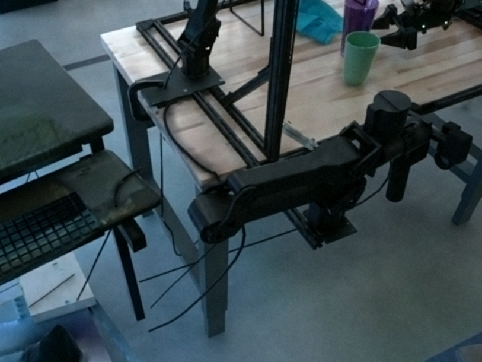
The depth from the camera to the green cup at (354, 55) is 1.3 meters.
